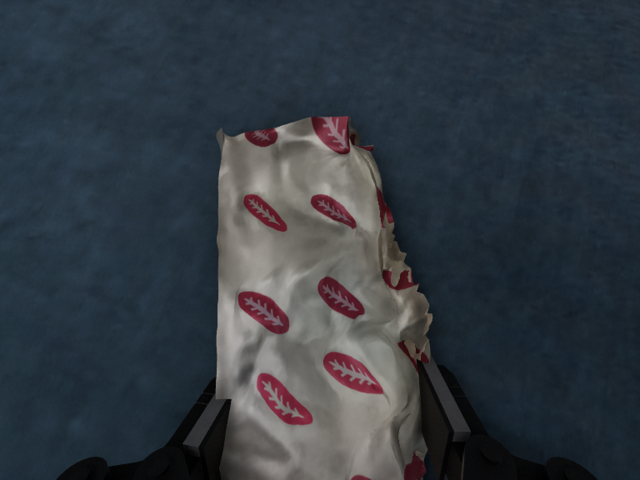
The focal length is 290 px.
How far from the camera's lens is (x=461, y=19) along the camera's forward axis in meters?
0.18

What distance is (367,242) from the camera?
12.4 cm

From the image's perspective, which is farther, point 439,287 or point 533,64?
point 533,64

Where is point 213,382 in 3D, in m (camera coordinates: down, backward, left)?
(0.053, -0.107, 0.040)

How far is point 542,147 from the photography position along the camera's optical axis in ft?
0.51

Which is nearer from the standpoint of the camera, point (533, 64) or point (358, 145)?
point (358, 145)

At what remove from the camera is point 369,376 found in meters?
0.11

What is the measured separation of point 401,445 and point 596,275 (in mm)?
126

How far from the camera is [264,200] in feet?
0.39

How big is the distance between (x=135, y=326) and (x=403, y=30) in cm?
22.2

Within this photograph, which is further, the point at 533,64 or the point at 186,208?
the point at 533,64

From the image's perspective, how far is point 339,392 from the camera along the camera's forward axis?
10.4 centimetres

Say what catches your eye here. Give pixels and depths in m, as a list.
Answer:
- snack package [300, 294]: 0.111 m

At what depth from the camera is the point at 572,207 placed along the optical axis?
14.8 centimetres

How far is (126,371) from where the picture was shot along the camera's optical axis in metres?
0.13

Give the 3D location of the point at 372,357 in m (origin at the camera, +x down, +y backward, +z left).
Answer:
(0.045, -0.109, -0.020)

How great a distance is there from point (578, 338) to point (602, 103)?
0.437 ft

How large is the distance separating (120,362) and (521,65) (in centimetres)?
26.6
